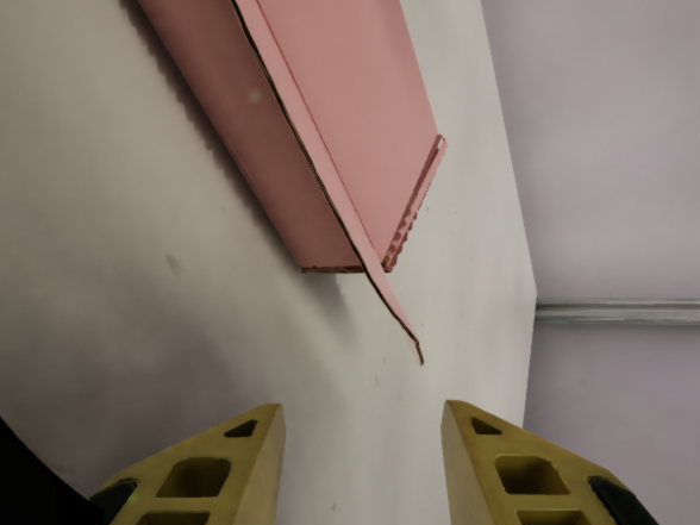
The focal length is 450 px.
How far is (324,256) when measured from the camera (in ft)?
0.58

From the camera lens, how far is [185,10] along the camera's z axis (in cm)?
12.4

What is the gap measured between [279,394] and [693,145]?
0.65 m

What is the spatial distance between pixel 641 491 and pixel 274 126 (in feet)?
2.13

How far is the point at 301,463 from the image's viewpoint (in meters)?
0.18

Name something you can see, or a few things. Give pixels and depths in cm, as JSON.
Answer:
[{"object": "pink cardboard box", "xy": [314, 106], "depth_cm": 13.2}]

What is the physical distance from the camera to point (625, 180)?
2.052 ft

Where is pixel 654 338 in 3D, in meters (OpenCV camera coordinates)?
(0.484, 0.120, 0.706)

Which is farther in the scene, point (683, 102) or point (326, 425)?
point (683, 102)

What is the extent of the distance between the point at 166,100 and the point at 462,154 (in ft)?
1.06

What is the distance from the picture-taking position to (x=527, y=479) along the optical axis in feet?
0.29

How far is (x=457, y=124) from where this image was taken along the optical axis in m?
0.40

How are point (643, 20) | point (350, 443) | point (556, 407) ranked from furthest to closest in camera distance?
point (556, 407) > point (643, 20) > point (350, 443)

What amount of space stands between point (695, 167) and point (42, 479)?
2.450 feet

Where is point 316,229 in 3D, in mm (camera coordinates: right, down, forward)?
(-12, -13, 167)

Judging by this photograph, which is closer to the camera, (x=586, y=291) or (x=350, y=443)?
(x=350, y=443)

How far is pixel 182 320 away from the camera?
139 millimetres

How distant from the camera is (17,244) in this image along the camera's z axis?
0.335ft
